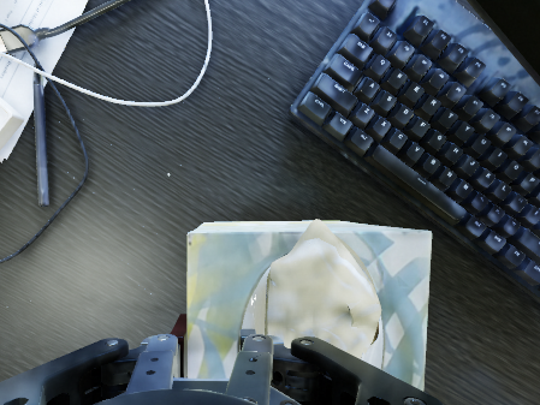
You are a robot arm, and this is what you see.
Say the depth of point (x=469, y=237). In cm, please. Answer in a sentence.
It's roughly 36 cm from the lens.
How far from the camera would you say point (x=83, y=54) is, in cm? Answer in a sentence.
Its depth is about 34 cm.
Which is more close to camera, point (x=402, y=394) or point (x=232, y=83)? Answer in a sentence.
I'd say point (x=402, y=394).
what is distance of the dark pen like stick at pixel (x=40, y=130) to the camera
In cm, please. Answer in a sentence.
I'd estimate 32 cm.
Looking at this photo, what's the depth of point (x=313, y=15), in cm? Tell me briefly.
Roughly 37 cm from the viewpoint.
